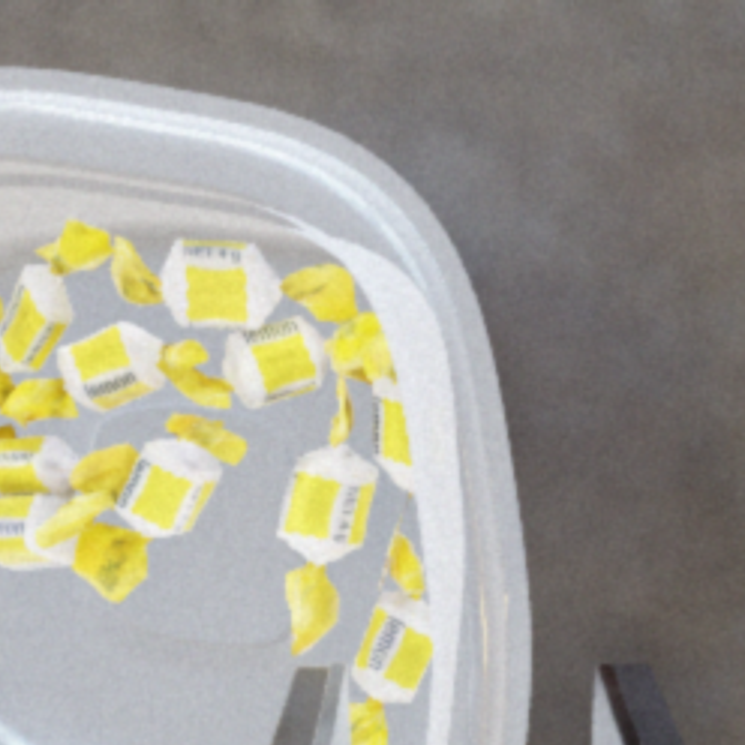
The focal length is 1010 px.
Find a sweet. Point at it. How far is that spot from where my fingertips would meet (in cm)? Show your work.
Where the fingertips would meet: at (472, 727), depth: about 13.9 cm
Sweet: at (187, 286), depth: about 20.6 cm
Forward = object depth - fingertip depth = 20.6 - 13.9 = 6.7 cm
Right of the fingertips: about -5.6 cm
Down from the fingertips: about -7.0 cm
Distance = sqrt(forward^2 + right^2 + down^2) = sqrt(6.7^2 + (-5.6)^2 + (-7.0)^2) = 11.2 cm
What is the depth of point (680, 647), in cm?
20.0
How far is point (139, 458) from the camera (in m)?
0.216
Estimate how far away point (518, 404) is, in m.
0.201
